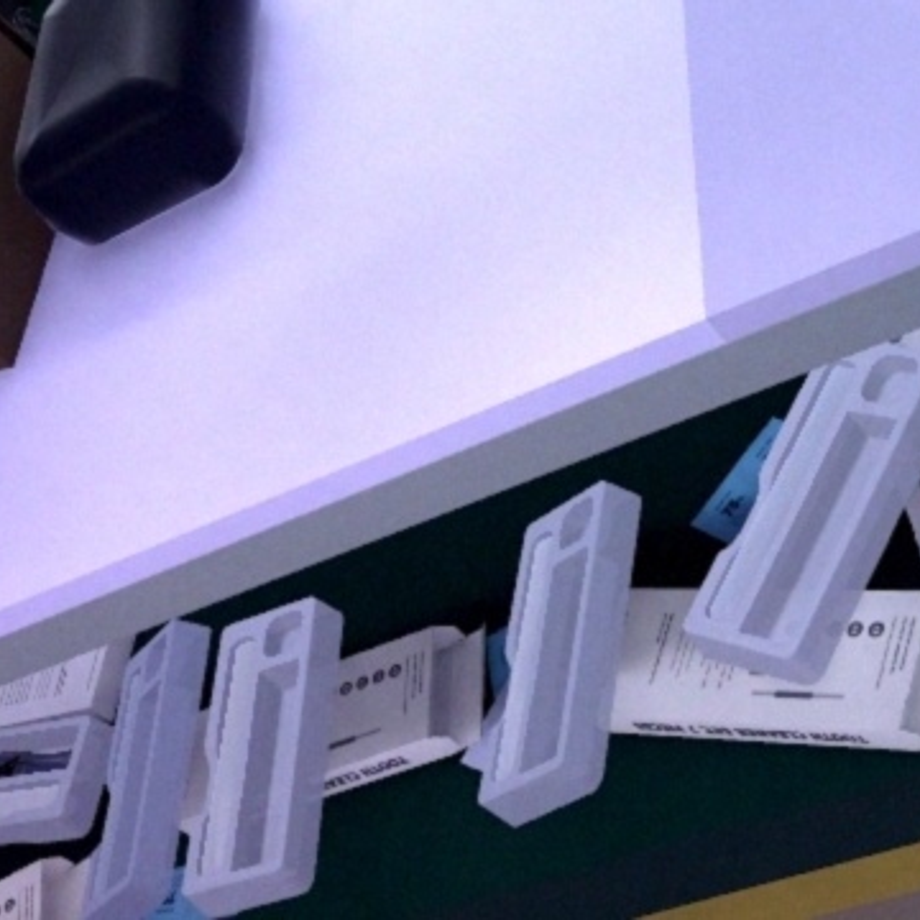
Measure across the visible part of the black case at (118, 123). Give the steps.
True size: about 13.8 cm
Opposite edges: (21, 123), (247, 123)
Size in the image = 247 - 21 = 226 px
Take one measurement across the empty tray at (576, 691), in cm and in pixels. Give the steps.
True size: about 24.5 cm
Opposite edges: (535, 817), (593, 485)
Size in the image = sqrt((593 - 535)^2 + (817 - 485)^2) = 337 px
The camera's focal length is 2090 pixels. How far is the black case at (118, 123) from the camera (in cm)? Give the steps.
Distance = focal length * true size / size in the image = 2090 * 13.8 / 226 = 127.6 cm
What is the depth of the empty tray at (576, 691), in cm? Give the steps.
Distance = focal length * true size / size in the image = 2090 * 24.5 / 337 = 151.9 cm
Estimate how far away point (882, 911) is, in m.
1.25
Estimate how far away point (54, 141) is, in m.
1.21
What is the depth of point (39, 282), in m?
1.29
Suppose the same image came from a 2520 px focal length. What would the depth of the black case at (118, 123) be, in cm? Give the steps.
Distance = focal length * true size / size in the image = 2520 * 13.8 / 226 = 153.9 cm
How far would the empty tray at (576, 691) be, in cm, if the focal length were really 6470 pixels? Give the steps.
Distance = focal length * true size / size in the image = 6470 * 24.5 / 337 = 470.4 cm
